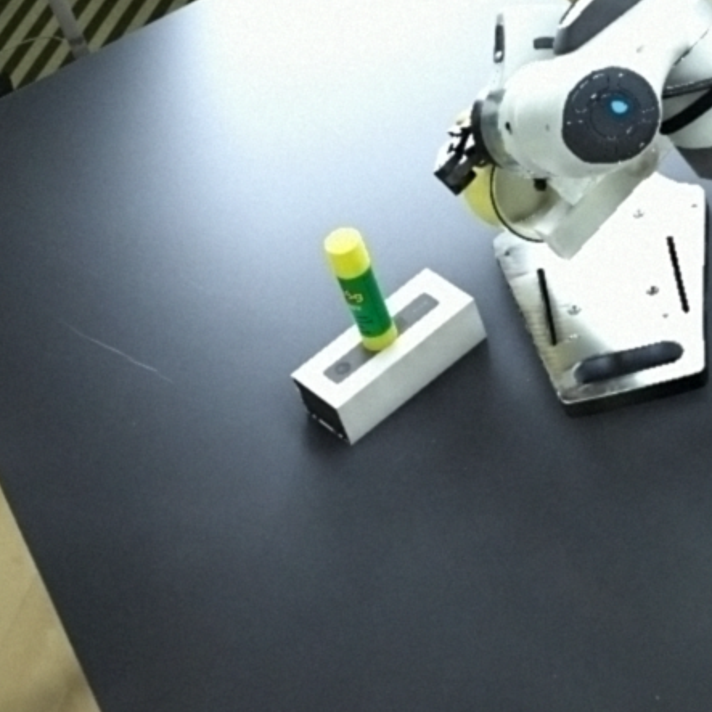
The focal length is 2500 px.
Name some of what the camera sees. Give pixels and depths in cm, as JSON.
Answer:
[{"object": "glue stick", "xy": [360, 299], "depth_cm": 204.7}, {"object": "silver metal plate", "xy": [626, 301], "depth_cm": 208.3}]

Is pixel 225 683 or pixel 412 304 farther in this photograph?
pixel 412 304

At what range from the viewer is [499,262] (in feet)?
7.110

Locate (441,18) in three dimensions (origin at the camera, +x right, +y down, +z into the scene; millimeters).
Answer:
(85, -334, 2465)

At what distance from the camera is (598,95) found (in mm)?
1740

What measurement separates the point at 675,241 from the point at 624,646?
0.409 meters

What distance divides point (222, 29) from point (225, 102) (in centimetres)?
12.3

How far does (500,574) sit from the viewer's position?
1.941m

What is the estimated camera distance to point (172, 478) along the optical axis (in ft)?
6.947

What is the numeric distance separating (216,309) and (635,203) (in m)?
0.389

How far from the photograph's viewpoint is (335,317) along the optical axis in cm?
220.1

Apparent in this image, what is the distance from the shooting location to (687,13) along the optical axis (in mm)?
1784

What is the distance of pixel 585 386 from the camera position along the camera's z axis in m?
2.028

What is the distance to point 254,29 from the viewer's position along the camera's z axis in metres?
2.542

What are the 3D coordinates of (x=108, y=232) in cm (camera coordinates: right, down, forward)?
(-23.6, -11.8, 237.7)

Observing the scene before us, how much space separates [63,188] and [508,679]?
0.809 metres

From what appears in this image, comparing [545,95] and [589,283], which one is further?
[589,283]
